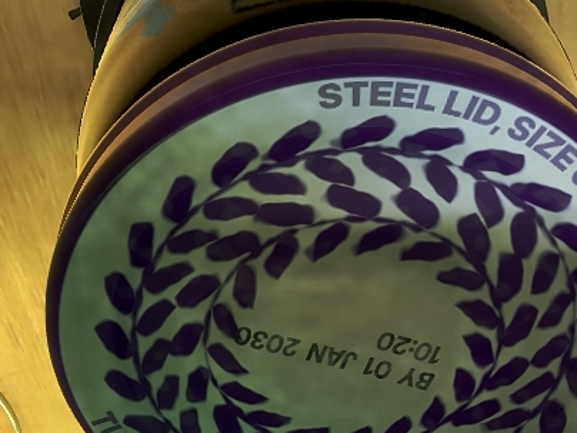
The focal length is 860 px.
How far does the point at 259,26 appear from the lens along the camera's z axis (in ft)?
0.30

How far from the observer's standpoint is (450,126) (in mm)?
77

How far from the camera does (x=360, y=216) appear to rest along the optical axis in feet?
0.27

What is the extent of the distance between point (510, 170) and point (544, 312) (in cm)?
1.8

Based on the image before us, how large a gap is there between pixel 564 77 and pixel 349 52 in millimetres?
37

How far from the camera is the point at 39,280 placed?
0.816ft

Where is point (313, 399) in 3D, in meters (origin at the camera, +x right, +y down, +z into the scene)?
(0.003, 0.020, 0.095)

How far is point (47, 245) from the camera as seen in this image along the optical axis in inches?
9.54

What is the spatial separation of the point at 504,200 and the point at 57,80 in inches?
6.29

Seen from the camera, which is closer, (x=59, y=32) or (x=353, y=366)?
(x=353, y=366)

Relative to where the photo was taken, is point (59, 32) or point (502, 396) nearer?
point (502, 396)

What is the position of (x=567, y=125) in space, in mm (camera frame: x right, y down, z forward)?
(25, -8, 78)

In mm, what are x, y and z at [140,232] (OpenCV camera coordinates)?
(-14, 2, 82)

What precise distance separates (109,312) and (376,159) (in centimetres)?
3.1

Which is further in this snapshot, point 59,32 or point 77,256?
point 59,32

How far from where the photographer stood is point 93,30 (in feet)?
0.68

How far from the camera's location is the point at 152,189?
0.08 meters

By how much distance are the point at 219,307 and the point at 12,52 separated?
148 mm

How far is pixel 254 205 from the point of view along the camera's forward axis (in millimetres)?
82

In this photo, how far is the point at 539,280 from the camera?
88mm
